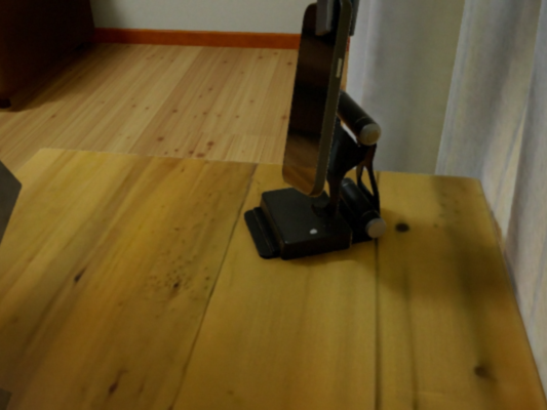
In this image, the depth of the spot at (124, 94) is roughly 223.9 cm.
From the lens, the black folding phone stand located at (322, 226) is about 53.6 cm away.
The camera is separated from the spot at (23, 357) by 42.8 cm.
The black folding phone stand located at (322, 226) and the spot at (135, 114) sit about 169.7 cm from each other.
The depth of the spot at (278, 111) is 209.8 cm.
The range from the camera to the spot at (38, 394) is 40.0 cm.
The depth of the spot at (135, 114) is 208.3 cm.
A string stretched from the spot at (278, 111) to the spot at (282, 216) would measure 159.5 cm.
